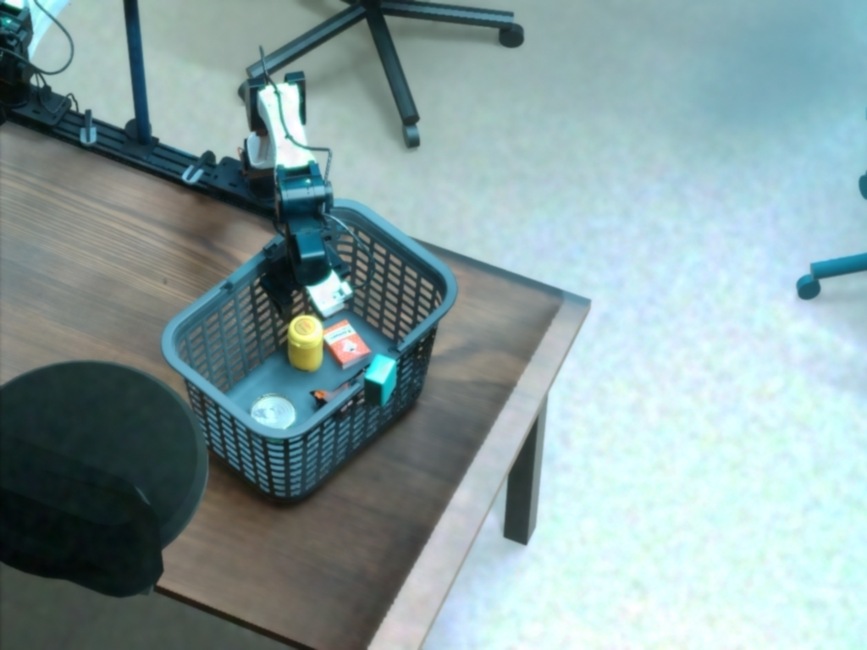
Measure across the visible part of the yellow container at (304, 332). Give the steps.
Real size ≈ 5.5 cm
Edges: (288, 344), (322, 344)
Size in pixels = 322 - 288 = 34 px
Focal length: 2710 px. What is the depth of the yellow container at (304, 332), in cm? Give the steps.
Depth = focal length × real size / size in pixels = 2710 × 5.5 / 34 = 438.4 cm
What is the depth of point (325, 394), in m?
4.428
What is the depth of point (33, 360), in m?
4.531
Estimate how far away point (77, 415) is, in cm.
275.7
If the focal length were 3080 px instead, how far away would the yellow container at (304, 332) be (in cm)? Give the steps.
Depth = focal length × real size / size in pixels = 3080 × 5.5 / 34 = 498.2 cm
